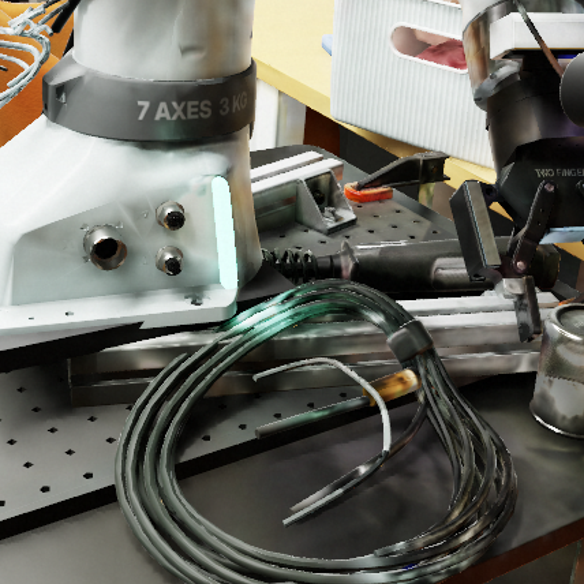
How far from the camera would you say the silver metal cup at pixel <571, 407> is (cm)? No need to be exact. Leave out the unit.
67

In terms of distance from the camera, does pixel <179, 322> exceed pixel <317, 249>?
no

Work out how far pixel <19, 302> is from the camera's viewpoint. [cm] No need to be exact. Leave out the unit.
63

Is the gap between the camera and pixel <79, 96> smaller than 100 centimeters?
yes

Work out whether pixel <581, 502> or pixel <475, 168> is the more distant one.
pixel <475, 168>

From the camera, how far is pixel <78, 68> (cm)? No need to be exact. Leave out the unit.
63

